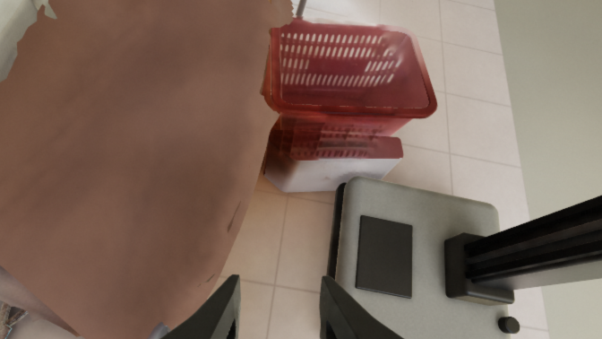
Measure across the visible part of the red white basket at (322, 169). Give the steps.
Actual span ≈ 38.9 cm
Opposite edges: (265, 159), (392, 167)
Span in the image = √((392 − 265)² + (167 − 159)²) = 127 px
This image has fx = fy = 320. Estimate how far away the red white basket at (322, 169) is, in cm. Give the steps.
Distance from the camera = focal length × actual span / span in the image = 320 × 38.9 / 127 = 98.0 cm
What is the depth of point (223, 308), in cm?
8.2
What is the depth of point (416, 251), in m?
0.87
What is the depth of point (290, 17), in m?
0.30
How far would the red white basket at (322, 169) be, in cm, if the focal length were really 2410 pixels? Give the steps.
Distance from the camera = focal length × actual span / span in the image = 2410 × 38.9 / 127 = 738.2 cm
